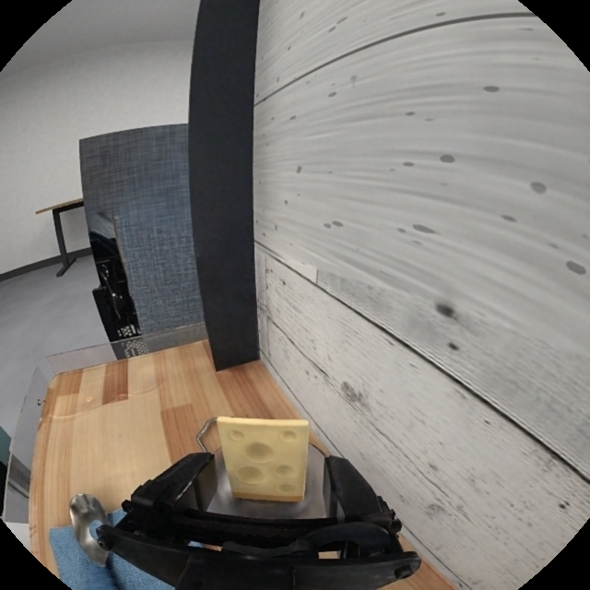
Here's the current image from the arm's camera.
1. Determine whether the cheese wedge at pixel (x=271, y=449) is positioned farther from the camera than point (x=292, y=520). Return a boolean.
true
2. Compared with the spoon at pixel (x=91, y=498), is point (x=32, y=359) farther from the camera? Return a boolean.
true
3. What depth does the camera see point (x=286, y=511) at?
~97 mm
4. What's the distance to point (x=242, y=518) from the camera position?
~63 mm
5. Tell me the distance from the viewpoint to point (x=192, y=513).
~61 mm
